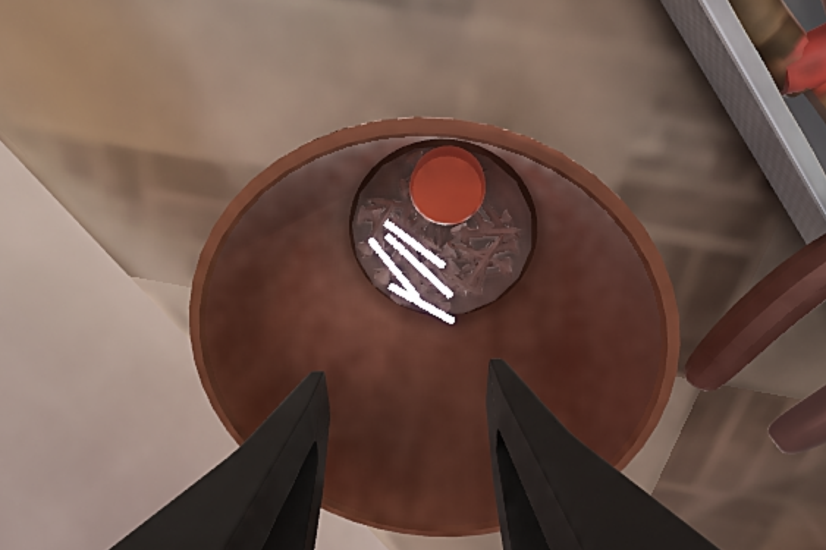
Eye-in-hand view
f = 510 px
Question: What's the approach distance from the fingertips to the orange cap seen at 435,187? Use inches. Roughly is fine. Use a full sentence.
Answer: Only counting the approach direction, the orange cap seen at 435,187 is forward of the fingertip plane by 4 in.

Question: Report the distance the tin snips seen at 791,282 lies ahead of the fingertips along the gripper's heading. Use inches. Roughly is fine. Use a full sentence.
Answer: Along the tool axis, the tin snips seen at 791,282 sits beyond the tool tip by 2 in.

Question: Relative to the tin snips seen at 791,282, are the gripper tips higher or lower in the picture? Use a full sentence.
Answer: The gripper tips are lower in the picture.

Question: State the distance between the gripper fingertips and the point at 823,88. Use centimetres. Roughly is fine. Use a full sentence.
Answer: The point at 823,88 sits 17 cm from the gripper's fingertips.

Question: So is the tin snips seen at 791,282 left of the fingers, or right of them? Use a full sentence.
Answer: With respect to the fingers, the tin snips seen at 791,282 is located on the right.

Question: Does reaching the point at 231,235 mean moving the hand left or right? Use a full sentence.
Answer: For alignment with the point at 231,235, the direction of travel is left.

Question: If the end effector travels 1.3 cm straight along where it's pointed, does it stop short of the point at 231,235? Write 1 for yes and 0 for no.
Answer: 1

